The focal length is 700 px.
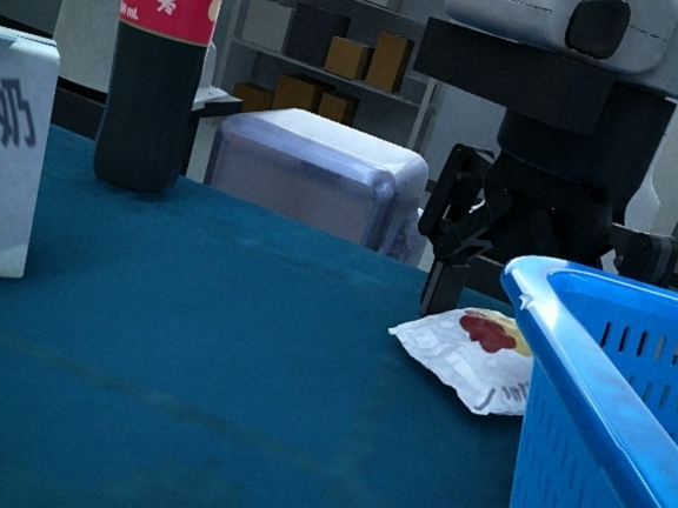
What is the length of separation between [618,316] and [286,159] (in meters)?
0.502

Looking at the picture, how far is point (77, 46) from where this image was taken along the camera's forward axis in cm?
71.8

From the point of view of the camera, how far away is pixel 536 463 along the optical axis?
0.714 feet

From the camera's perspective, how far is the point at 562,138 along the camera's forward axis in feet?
1.018

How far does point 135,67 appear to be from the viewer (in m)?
0.462

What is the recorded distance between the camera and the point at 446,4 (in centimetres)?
30.1

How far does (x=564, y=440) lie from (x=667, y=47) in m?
0.182

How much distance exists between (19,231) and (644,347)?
0.275 meters

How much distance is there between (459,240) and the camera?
383mm

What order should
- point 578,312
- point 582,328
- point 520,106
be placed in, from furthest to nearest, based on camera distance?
point 520,106 → point 578,312 → point 582,328

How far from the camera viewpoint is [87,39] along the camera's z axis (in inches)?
28.09

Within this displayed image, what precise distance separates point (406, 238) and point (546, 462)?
1.966 feet

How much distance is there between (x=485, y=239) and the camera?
0.386m

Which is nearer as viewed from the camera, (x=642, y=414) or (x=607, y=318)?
(x=642, y=414)

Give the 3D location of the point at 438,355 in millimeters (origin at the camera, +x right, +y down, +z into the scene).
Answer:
(53, 54, 366)

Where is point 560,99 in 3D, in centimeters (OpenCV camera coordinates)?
(8.4, -5.8, 25.9)

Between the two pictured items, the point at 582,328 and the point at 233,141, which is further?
the point at 233,141
